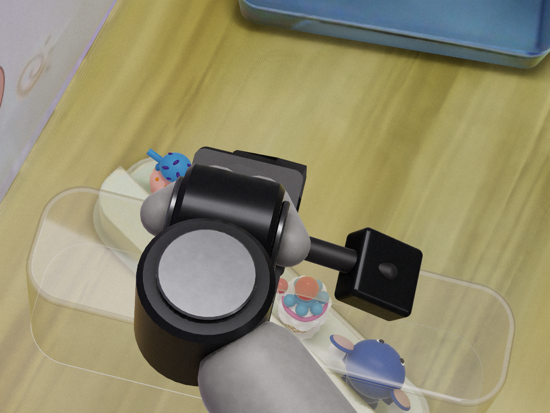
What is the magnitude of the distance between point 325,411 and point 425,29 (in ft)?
2.24

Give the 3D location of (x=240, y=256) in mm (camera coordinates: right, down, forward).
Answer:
(-16, 23, 684)

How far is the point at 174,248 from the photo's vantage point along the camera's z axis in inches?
26.88

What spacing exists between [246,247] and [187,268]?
0.03 meters

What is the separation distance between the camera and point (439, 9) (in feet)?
4.25

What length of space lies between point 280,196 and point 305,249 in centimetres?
3.1

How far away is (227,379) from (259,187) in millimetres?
114

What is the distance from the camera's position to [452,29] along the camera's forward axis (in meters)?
1.29

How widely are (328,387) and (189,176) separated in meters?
0.13

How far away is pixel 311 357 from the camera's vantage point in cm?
68.1

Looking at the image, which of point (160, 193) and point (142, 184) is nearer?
point (160, 193)

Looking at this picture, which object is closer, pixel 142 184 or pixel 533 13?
pixel 142 184

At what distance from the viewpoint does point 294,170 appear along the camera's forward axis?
874 mm

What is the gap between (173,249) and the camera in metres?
0.68

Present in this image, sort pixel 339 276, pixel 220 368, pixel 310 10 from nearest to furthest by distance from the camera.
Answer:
pixel 220 368, pixel 339 276, pixel 310 10

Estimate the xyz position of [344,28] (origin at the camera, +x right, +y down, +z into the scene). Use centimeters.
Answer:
(5.8, -14.9, 125.2)

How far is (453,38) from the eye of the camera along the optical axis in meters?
1.24

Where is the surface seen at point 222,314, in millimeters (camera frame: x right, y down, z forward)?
(-23, 48, 669)

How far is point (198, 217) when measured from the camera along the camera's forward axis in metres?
0.73

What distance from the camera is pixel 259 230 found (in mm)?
726

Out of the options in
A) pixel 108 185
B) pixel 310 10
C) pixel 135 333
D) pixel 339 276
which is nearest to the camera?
pixel 135 333

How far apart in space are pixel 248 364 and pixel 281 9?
663 mm

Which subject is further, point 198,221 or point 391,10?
point 391,10
